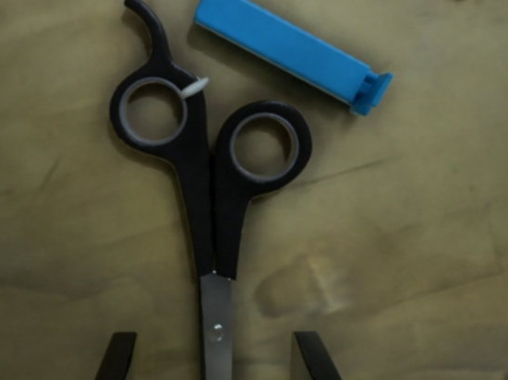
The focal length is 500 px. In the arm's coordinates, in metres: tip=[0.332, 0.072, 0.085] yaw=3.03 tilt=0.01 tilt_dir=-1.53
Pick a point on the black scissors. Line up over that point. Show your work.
Black scissors: at (227, 210)
Spot straight below the gripper: (211, 317)
Offset right in the picture ≈ 0.005 m
Offset up in the picture ≈ 0.035 m
Picture right, in the arm's axes = (cos(yaw), sin(yaw)) = (cos(3.03), sin(3.03)) = (-0.994, 0.111)
Picture up, in the arm's axes = (-sin(yaw), cos(yaw)) = (-0.111, -0.994)
Move = offset right × picture right + offset up × picture up = 0.005 × (-0.994, 0.111) + 0.035 × (-0.111, -0.994) = (-0.009, -0.034) m
Goal = tip + move = (0.332, 0.072) + (-0.009, -0.034) = (0.323, 0.038) m
Distance to move = √((-0.009)² + (-0.034)²) = 0.035 m
Already lined up (within 0.02 m)? 0.035 ≥ 0.02, so no
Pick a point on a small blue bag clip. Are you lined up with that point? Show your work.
Small blue bag clip: at (283, 50)
Spot straight below the gripper: (211, 317)
Offset right in the picture ≈ 0.021 m
Offset up in the picture ≈ 0.082 m
Picture right, in the arm's axes = (cos(yaw), sin(yaw)) = (cos(3.03), sin(3.03)) = (-0.994, 0.111)
Picture up, in the arm's axes = (-sin(yaw), cos(yaw)) = (-0.111, -0.994)
Move = offset right × picture right + offset up × picture up = 0.021 × (-0.994, 0.111) + 0.082 × (-0.111, -0.994) = (-0.030, -0.079) m
Goal = tip + move = (0.332, 0.072) + (-0.030, -0.079) = (0.302, -0.007) m
Distance to move = √((-0.030)² + (-0.079)²) = 0.085 m
Lined up (within 0.02 m)? 0.085 ≥ 0.02, so no
